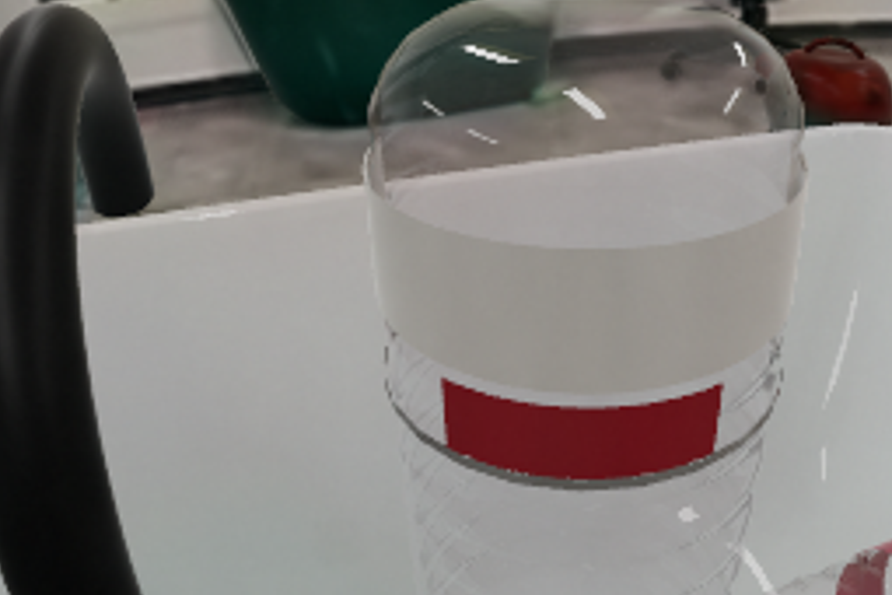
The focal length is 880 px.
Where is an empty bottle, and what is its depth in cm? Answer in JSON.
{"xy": [662, 215], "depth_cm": 9.8}
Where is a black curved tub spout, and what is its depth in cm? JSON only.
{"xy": [54, 449], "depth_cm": 12.6}
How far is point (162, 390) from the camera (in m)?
0.860
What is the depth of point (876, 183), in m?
0.989
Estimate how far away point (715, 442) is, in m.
0.114
